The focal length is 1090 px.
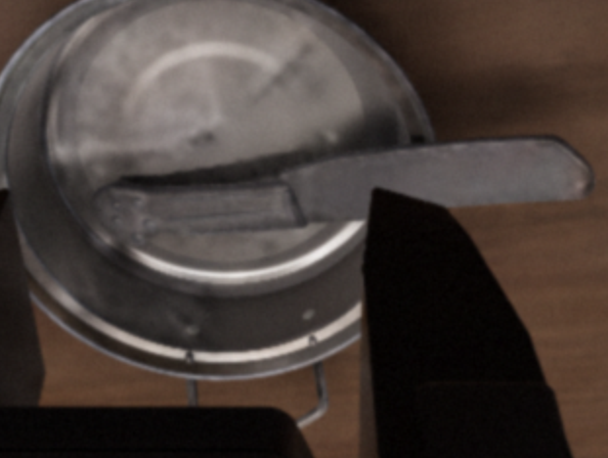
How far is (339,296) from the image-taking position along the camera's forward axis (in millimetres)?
262

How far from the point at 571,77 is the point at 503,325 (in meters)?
0.175

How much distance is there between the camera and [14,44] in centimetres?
25.1

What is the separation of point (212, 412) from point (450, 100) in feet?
0.706

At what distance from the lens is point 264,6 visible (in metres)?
0.243

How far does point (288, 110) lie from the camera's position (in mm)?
255

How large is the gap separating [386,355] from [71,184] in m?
0.191

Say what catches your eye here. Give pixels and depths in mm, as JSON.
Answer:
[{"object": "grey knife", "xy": [272, 208], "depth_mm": 245}]

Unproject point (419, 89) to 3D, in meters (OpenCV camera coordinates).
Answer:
(0.027, -0.033, 0.255)

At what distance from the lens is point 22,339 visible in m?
0.116

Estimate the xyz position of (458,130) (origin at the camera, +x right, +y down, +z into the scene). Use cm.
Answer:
(3.7, -2.4, 26.0)

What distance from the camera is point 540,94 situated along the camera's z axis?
0.255 meters

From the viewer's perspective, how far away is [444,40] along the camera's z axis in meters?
0.249

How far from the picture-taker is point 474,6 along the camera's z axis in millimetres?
245

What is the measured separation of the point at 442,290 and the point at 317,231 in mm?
178
